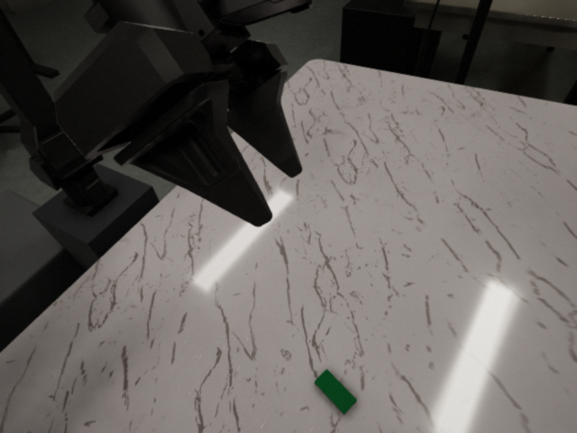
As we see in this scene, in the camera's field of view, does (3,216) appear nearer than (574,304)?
No

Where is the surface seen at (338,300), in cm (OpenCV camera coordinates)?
(6.4, 10.7, 44.8)

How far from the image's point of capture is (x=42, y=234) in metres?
0.671

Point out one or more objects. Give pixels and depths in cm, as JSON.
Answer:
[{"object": "green domino", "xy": [340, 400], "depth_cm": 36.6}]

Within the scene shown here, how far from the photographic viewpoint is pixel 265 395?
38.0 cm

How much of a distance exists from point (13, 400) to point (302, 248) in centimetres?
38.0

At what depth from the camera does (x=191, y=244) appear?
520 mm

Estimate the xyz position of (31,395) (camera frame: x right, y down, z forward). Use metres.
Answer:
(-0.287, 0.200, 0.393)

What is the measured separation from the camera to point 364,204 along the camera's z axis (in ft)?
1.816

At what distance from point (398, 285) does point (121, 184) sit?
0.489 m

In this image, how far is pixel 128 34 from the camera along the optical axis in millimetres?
123

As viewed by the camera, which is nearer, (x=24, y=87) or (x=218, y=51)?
(x=218, y=51)

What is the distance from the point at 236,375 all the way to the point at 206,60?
0.347 metres

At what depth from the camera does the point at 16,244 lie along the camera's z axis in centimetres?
65.7

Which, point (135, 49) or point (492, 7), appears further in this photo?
point (492, 7)

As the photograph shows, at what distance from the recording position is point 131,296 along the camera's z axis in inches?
18.45

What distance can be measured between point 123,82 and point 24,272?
647 mm

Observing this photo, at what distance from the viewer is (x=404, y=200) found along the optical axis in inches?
21.81
